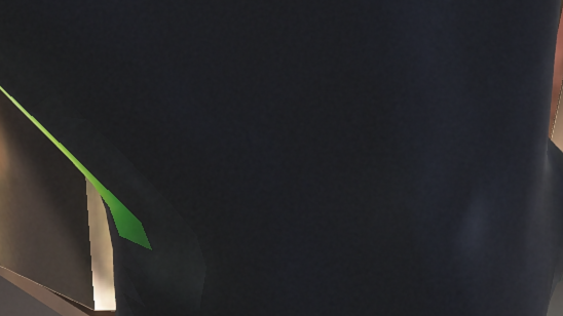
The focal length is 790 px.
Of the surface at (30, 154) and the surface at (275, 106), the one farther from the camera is the surface at (30, 154).
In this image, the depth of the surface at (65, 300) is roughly 14 centimetres.
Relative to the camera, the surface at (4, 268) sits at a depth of 15 centimetres.
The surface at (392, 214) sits 4 centimetres from the camera.
